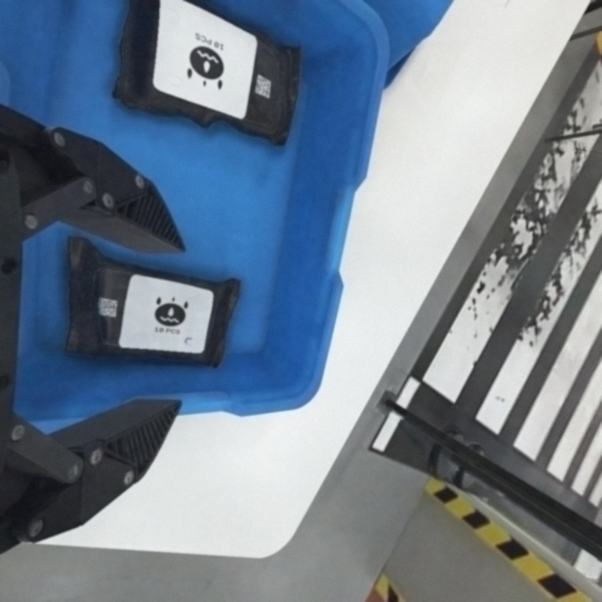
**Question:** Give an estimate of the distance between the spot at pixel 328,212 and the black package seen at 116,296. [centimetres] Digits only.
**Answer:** 18.0

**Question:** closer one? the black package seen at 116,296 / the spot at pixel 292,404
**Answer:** black package seen at 116,296

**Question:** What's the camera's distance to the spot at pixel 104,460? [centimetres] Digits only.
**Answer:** 11.5

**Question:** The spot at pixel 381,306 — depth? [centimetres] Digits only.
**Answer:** 42.2

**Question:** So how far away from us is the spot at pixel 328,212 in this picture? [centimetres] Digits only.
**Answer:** 28.4

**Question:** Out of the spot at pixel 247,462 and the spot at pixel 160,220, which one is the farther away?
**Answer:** spot at pixel 247,462

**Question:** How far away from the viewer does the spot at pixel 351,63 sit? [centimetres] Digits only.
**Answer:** 26.8

